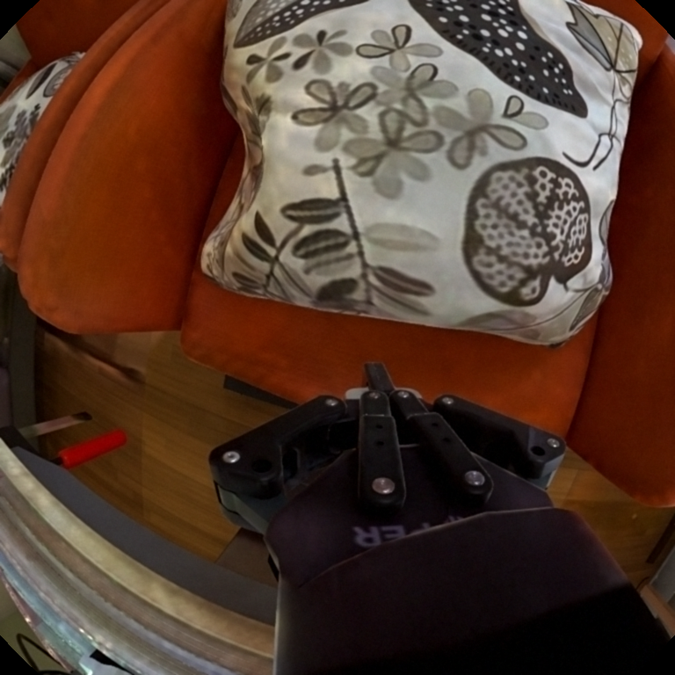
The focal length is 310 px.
* **required TCP move to reach the cushion @ column 461, row 228:** Right 6.0 centimetres / up 8.6 centimetres / forward 2.9 centimetres.
* **the point at column 322, row 141 left-right relation to gripper:** Left.
* **Euclidean distance to the point at column 331, row 176 from fingertips:** 12.8 centimetres.
* **offset from gripper axis to the point at column 123, row 103:** Left 21.9 centimetres / up 23.1 centimetres.
* **Wrist-cam up/down from the gripper axis toward the point at column 322, row 141:** Up.
* **end effector to the point at column 322, row 141 axial:** 4.5 centimetres.
